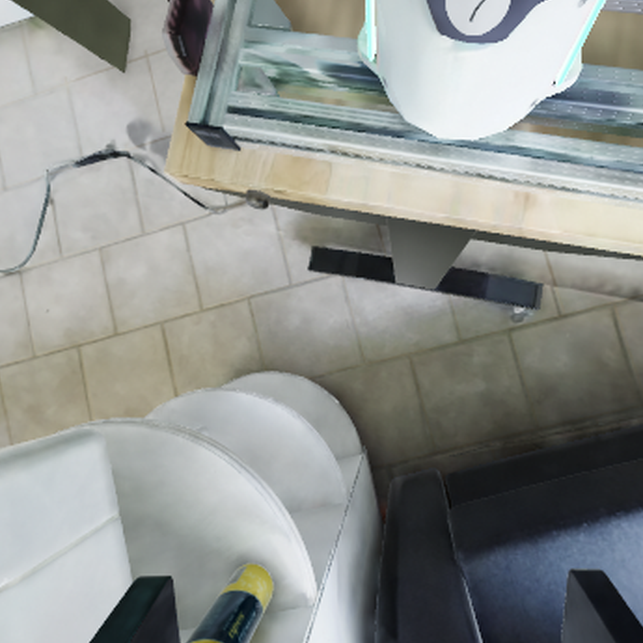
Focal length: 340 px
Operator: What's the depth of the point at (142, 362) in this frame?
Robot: In this image, the depth of the point at (142, 362) is roughly 123.9cm.
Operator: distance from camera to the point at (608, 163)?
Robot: From the lens, the point at (608, 163) is about 25.7cm away.
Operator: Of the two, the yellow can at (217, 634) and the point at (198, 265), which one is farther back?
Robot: In this photo, of the yellow can at (217, 634) and the point at (198, 265), the more distant one is the point at (198, 265).
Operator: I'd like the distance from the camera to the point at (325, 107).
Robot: The distance between the camera and the point at (325, 107) comes out to 31.2cm.
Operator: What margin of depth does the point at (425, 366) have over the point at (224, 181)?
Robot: Relative to the camera, the point at (425, 366) is deeper than the point at (224, 181) by 62.8cm.
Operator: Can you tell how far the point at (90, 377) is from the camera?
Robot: The photo places the point at (90, 377) at a depth of 128.5cm.
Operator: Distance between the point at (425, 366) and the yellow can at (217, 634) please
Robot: The point at (425, 366) and the yellow can at (217, 634) are 78.2cm apart.
